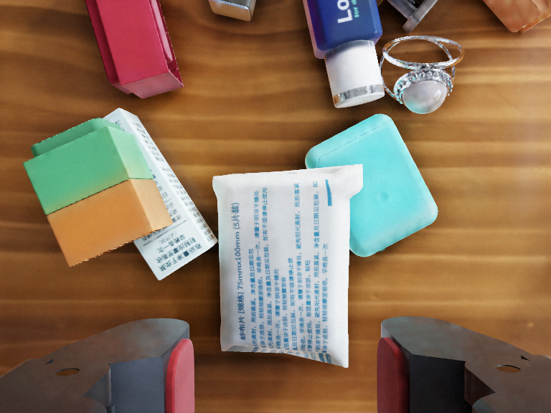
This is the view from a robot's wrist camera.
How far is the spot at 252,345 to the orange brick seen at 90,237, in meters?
~0.080 meters.
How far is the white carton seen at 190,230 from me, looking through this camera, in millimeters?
~210 millimeters.
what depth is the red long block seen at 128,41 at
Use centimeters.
~20.1 centimeters.
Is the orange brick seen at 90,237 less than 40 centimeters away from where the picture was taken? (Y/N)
Y.
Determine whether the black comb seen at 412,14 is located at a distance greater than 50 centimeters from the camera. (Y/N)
N.
